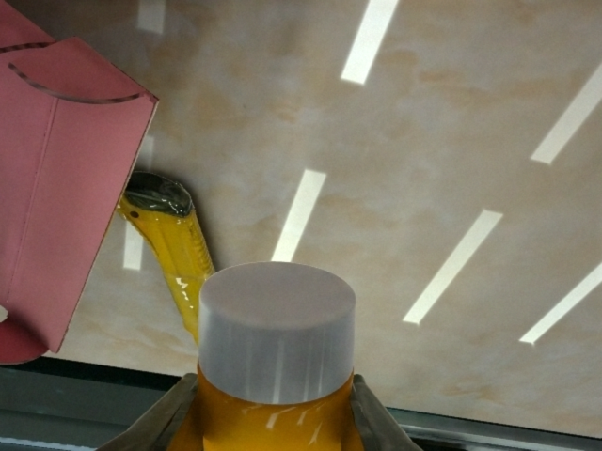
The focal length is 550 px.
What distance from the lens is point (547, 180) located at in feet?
0.750

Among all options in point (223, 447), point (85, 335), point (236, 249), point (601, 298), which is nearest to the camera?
point (223, 447)

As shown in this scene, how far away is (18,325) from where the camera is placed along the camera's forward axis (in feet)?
0.662

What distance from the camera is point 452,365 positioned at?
33.9cm

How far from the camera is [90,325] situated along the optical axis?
0.314 metres

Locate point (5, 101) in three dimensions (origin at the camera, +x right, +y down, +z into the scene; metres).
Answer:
(-0.076, -0.032, 0.141)

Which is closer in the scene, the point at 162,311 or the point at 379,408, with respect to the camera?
the point at 379,408

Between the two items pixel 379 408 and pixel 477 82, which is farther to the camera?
pixel 477 82

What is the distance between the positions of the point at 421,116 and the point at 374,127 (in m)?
0.018

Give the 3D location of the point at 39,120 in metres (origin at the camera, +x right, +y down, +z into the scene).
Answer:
(-0.066, -0.026, 0.140)

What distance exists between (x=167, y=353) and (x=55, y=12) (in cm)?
21.4

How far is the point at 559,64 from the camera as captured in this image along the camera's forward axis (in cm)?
19.0

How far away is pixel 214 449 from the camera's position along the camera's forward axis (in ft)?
0.452

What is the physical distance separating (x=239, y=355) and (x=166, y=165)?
5.43 inches

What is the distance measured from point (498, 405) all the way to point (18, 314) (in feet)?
1.017

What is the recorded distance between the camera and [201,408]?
12.8cm

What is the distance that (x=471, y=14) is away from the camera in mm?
178
